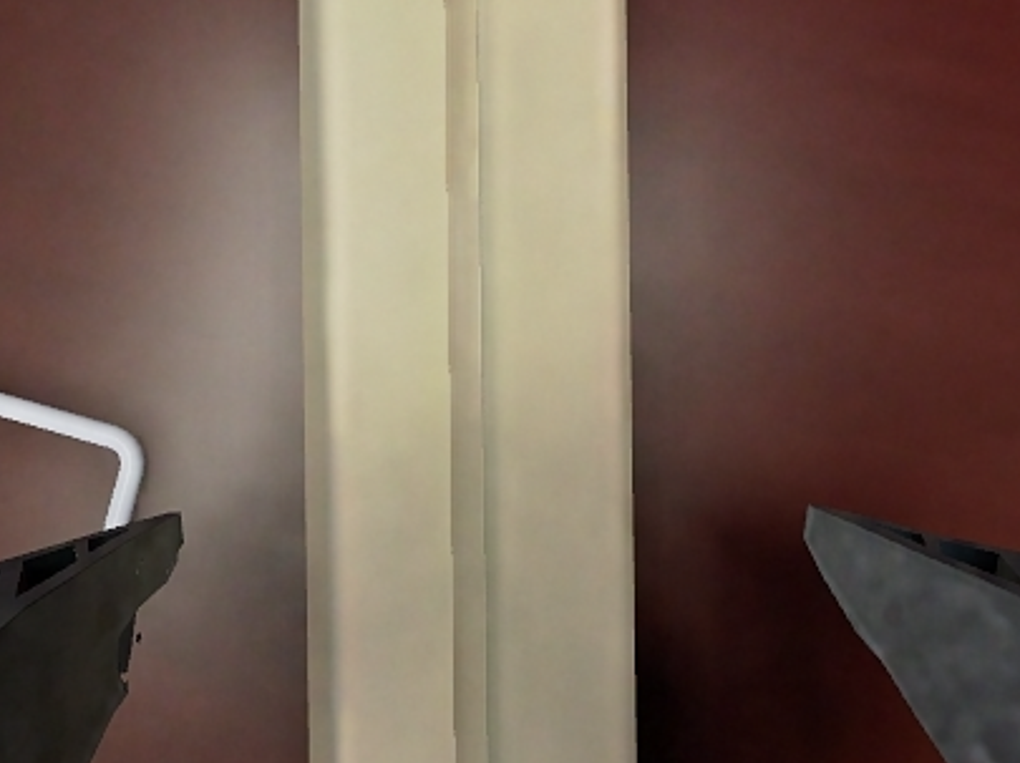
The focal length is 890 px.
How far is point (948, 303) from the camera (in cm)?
16.0
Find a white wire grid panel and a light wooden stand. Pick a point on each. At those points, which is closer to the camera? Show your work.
White wire grid panel: pixel (129, 487), depth ≈ 16.3 cm
Light wooden stand: pixel (477, 6), depth ≈ 14.2 cm
Compare the depths: 14.2 < 16.3
Closer to the camera: light wooden stand
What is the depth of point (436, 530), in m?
0.142
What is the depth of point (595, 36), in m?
0.141
